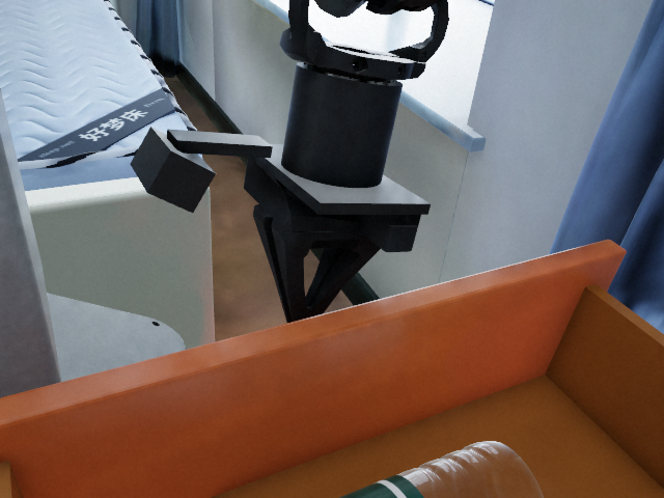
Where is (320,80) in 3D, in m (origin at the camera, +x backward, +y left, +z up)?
(-0.289, 0.006, 0.082)

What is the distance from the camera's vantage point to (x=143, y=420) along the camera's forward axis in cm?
28.7

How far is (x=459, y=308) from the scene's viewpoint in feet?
1.159

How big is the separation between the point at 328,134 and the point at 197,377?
5.32 inches

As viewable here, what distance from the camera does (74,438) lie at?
0.894 ft

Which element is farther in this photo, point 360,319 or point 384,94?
point 360,319

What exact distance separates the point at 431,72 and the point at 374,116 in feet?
3.253

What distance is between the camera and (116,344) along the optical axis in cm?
75.2

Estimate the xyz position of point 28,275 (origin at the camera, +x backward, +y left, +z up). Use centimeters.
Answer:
(-32.6, 16.7, -1.5)

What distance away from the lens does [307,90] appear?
0.967ft

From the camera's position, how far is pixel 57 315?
2.398ft

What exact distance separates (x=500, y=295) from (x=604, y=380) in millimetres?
114

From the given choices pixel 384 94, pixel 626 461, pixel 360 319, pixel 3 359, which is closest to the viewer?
pixel 384 94

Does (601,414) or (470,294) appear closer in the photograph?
(470,294)

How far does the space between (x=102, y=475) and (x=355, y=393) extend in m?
0.145

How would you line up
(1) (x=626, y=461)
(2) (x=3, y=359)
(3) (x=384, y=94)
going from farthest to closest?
(1) (x=626, y=461) → (2) (x=3, y=359) → (3) (x=384, y=94)

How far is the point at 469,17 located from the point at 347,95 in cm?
160.4

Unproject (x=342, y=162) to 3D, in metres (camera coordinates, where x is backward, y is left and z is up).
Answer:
(-0.301, -0.006, 0.044)

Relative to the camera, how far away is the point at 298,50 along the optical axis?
0.923 ft

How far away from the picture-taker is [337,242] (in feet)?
1.112

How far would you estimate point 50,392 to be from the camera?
265 mm

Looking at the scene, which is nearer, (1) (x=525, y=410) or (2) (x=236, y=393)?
(2) (x=236, y=393)
